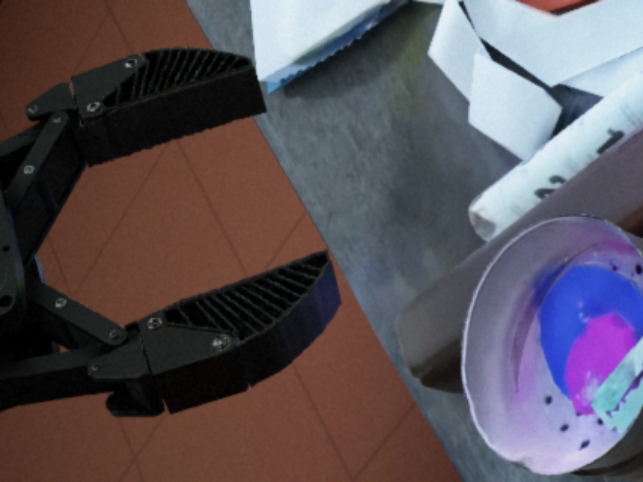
Prompt: How much distance separates the camera from pixel x=601, y=252?
A) 13.1 inches
B) 23.9 inches
Response: B

Prompt: Please tell me whether pixel x=595, y=154 or pixel x=172, y=318 is farther from the camera.
A) pixel x=172, y=318
B) pixel x=595, y=154
Response: B

Prompt: Check if pixel x=193, y=101 is closer to camera than pixel x=330, y=47.
A) Yes
B) No
Response: A

Prompt: What distance is the pink dish at x=490, y=329 from the camera at?
A) 7.0 inches
B) 24.7 inches
C) 13.1 inches
Response: B

